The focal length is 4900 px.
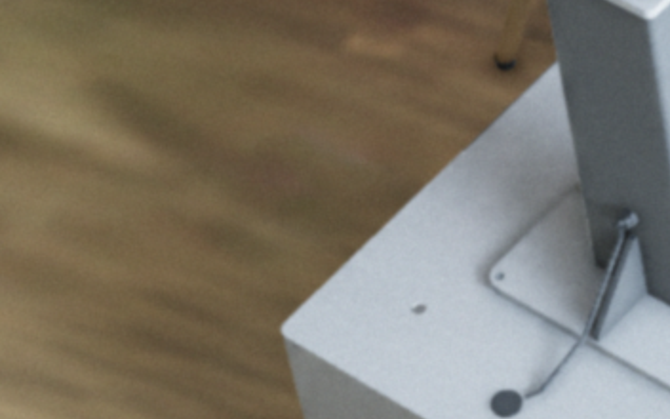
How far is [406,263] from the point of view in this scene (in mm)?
4306

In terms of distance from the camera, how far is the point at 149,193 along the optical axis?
4813mm

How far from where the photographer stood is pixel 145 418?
462.2cm

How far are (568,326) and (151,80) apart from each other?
830 millimetres

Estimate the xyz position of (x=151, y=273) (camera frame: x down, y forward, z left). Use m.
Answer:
(0.062, 4.743, 0.178)

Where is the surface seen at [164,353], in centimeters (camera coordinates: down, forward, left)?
(13.7, 467.2, 16.2)

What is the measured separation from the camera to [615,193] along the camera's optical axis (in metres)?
4.147

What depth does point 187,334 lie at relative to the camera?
468.3 cm

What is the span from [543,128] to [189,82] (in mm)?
618

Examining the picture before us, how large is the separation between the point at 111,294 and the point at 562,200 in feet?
1.964

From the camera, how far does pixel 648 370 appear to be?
4.170 metres

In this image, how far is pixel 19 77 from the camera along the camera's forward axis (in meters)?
4.948

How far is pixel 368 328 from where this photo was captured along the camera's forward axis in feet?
13.987

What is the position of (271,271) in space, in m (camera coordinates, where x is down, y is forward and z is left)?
(0.060, 4.720, 0.061)

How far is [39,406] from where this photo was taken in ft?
15.264
